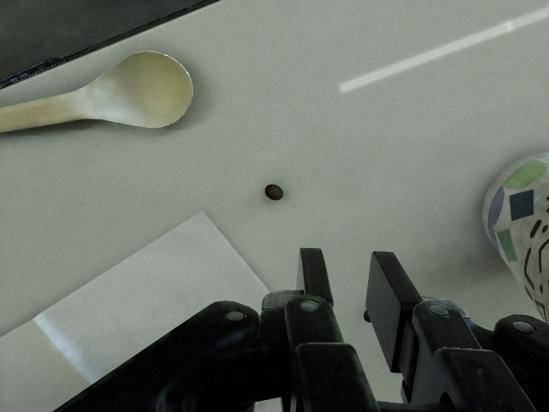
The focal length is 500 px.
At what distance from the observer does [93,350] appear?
0.955 ft

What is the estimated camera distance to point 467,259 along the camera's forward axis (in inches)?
10.81

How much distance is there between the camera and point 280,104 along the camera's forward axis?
24.7 centimetres

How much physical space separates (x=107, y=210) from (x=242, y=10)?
123 mm

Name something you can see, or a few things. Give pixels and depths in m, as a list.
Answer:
- spoon [138, 83]: 0.242 m

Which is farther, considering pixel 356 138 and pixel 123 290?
pixel 123 290

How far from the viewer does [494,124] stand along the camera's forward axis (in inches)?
9.84

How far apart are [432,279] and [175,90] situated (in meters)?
0.170

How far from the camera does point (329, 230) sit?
0.269 metres

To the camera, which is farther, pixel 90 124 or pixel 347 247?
pixel 347 247

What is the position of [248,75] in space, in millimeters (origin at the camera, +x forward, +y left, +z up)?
(243, 13, 63)

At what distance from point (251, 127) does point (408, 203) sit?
0.299ft

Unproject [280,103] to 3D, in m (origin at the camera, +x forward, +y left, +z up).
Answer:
(0.247, -0.003, 0.050)

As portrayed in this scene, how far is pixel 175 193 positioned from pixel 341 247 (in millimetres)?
93

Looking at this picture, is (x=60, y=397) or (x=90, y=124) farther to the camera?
(x=60, y=397)

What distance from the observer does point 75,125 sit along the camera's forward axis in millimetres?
251

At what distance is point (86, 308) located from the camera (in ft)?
0.927

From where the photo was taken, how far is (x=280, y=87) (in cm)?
24.4
